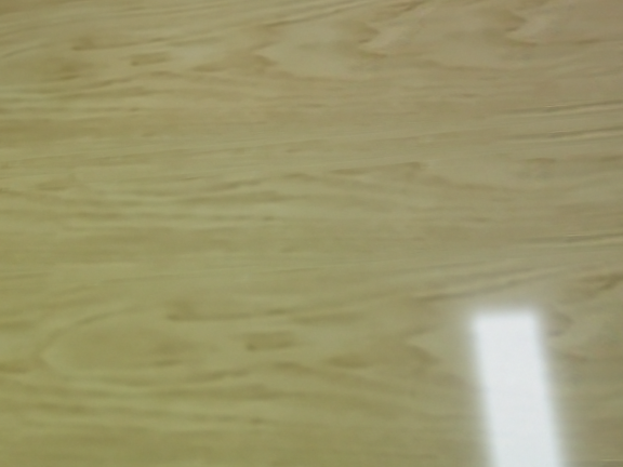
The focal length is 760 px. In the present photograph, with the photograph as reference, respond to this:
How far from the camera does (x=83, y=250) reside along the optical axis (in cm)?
35.8

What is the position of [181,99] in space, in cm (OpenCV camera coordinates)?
(-6.8, -7.0, 39.5)

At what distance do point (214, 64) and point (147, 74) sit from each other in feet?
0.122

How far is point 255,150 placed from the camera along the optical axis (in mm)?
373

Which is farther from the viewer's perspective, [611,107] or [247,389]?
[611,107]

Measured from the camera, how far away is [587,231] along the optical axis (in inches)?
12.95

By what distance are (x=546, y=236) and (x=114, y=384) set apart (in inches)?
7.77

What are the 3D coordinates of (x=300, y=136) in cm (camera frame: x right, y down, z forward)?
(-0.6, -4.8, 37.3)

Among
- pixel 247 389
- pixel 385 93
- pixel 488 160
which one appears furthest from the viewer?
pixel 385 93

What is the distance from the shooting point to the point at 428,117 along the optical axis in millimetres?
369

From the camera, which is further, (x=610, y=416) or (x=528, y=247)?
(x=528, y=247)

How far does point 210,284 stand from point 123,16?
0.601 ft

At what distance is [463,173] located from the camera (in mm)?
351

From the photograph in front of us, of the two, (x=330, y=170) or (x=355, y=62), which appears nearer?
(x=330, y=170)

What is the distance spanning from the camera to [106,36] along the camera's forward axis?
16.71 inches

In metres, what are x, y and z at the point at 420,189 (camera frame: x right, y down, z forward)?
(0.050, -0.020, 0.350)

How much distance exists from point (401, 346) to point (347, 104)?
0.130 meters

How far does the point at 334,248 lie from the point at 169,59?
0.493 feet

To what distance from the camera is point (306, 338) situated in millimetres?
322

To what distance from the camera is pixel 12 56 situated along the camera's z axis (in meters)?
0.426

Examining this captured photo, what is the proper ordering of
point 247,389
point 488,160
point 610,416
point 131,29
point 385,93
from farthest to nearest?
point 131,29
point 385,93
point 488,160
point 247,389
point 610,416

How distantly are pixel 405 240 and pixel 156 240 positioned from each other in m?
0.116

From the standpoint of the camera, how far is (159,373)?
0.323m
